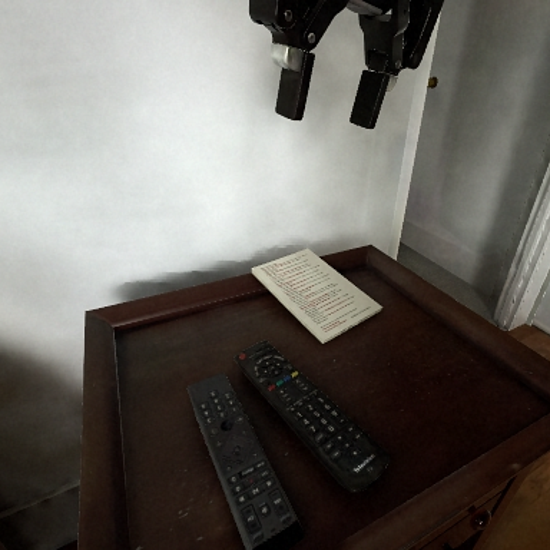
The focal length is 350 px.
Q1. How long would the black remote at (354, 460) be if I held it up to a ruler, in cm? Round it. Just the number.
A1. 21

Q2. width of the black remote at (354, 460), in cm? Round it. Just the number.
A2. 5

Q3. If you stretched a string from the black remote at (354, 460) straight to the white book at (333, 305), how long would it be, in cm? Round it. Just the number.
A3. 25

